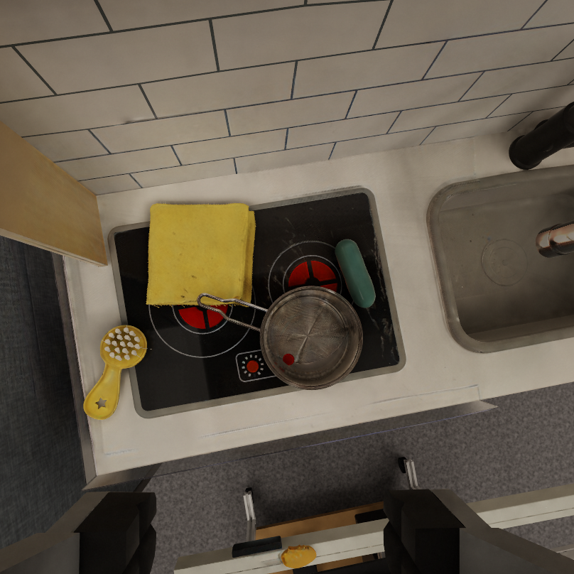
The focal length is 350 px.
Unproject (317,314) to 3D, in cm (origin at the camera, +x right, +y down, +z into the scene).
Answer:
(3.1, 2.9, 35.2)

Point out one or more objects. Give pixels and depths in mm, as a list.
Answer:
- silver pan [320,354]: 348 mm
- yellow brush [116,349]: 308 mm
- yellow folded cloth [210,236]: 348 mm

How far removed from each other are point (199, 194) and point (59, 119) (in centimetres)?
14.4

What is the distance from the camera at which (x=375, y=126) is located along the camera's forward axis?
32.7 cm

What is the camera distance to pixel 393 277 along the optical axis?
0.37 metres

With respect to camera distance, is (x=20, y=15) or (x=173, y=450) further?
(x=173, y=450)

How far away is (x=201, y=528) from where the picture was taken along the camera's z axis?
918mm

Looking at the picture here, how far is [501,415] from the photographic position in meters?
1.01

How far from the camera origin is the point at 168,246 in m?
0.34

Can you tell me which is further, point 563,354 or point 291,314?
point 563,354

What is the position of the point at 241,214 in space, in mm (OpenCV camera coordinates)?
(-46, -72, 353)

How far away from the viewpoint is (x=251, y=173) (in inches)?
14.53

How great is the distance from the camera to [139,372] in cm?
33.6

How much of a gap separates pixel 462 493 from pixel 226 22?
1208mm

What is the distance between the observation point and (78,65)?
0.20 meters

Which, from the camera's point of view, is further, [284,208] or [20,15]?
[284,208]

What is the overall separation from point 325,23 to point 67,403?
0.49 metres

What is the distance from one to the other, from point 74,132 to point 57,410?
1.100 feet
